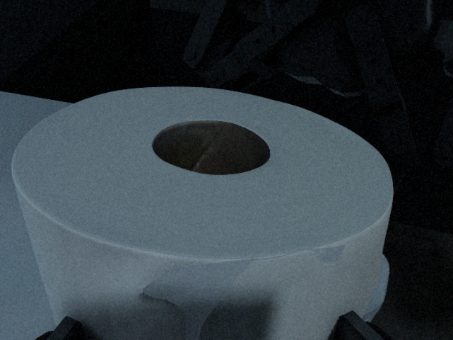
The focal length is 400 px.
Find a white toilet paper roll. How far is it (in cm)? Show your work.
Pixel: (172, 206)
Endpoints: (38, 267), (383, 246)
Size in pixels = √((383 − 38)² + (267 − 246)²) = 346 px
Physical size ≈ 10.9 cm
Depth = focal length × physical size / size in pixels = 400 × 10.9 / 346 = 12.6 cm
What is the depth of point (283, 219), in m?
0.12
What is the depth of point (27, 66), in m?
1.03
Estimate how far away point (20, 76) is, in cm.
101.5
